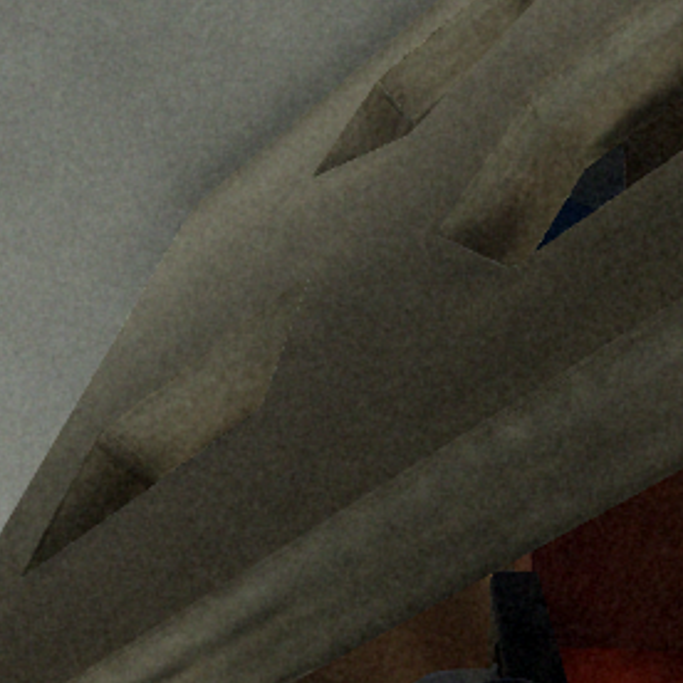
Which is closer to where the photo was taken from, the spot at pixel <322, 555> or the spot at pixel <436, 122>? The spot at pixel <322, 555>
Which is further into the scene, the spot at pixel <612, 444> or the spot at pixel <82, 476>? The spot at pixel <82, 476>
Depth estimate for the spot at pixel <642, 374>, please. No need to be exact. About 3 in
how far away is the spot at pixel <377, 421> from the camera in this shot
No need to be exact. About 4 in
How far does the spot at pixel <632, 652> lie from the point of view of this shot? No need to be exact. About 6 in
